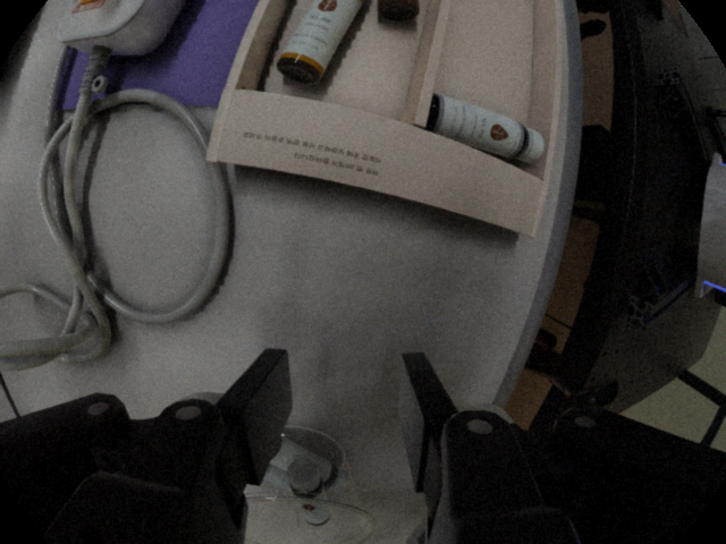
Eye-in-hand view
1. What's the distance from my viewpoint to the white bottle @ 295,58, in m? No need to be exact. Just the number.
0.10
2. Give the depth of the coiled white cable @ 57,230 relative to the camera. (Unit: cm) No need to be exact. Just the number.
10
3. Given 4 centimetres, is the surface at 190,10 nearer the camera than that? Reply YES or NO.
NO
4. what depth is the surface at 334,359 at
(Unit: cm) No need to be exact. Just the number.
18
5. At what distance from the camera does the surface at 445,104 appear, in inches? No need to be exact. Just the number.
5
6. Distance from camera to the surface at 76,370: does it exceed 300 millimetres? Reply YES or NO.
NO
